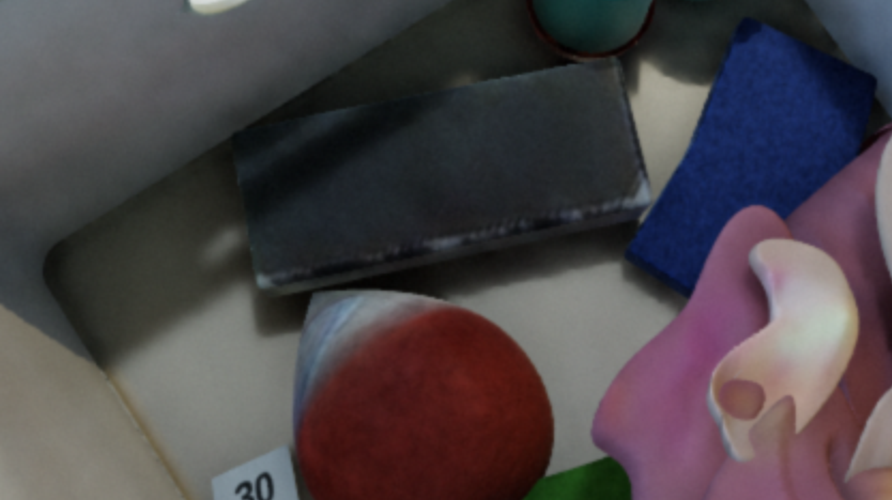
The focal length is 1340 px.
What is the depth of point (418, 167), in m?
0.414
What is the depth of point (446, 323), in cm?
37.4
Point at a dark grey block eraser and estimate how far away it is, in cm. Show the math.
Location: (471, 182)
Opposite edges: (244, 216), (637, 134)
Size in the image = √((637 − 244)² + (216 − 134)²) = 401 px
True size ≈ 12.4 cm
Depth = focal length × true size ÷ size in the image = 1340 × 12.4 ÷ 401 = 41.4 cm
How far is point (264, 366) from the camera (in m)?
0.424
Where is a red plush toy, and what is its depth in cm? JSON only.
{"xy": [418, 419], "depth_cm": 35.3}
